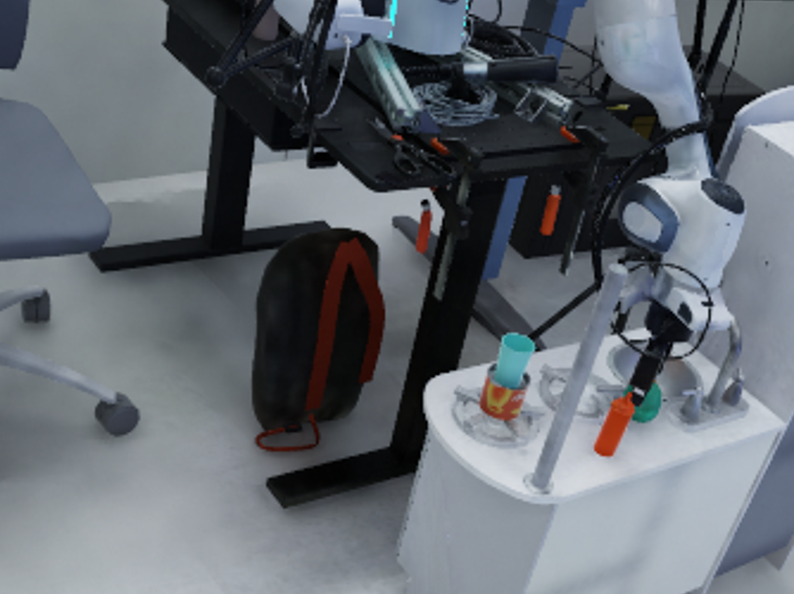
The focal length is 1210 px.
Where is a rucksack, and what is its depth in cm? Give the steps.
Pixel: (336, 305)
Edge pixels: (254, 339), (382, 339)
Size in the image = 382 − 254 = 128 px
Actual size ≈ 24.5 cm
Distance from the camera = focal length × actual size / size in the image = 1210 × 24.5 / 128 = 231.6 cm
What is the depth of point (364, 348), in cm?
234.0
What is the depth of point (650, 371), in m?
1.758
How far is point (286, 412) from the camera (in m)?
2.326
